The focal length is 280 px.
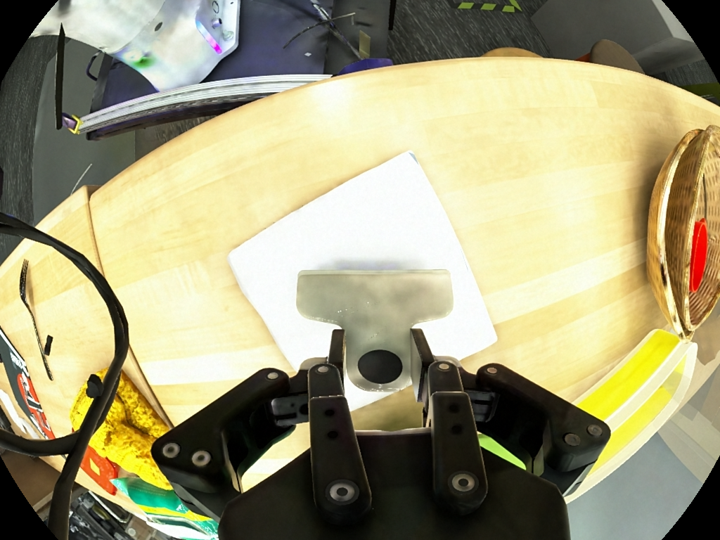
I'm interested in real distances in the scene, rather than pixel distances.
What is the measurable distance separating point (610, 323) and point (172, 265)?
408 millimetres

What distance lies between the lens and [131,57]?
0.183 meters

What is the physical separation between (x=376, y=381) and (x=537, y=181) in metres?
0.180

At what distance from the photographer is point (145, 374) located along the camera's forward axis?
8.47 inches

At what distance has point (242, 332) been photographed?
20.1cm

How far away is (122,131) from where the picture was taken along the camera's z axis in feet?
1.141

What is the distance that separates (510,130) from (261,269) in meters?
0.206

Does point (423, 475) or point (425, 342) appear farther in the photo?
point (425, 342)

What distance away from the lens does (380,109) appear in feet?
0.544

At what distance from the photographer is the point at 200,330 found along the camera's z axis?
20.1 cm

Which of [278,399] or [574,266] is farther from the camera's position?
[574,266]

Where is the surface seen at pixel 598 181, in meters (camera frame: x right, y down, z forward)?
(0.206, -0.077, 0.170)

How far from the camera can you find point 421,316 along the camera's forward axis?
147 millimetres

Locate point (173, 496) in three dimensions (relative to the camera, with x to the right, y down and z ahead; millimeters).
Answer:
(-247, 300, 222)

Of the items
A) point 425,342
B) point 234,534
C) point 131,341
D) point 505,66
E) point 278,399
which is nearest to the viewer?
point 234,534

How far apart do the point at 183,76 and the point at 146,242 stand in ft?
0.886

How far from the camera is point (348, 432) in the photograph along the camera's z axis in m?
0.063
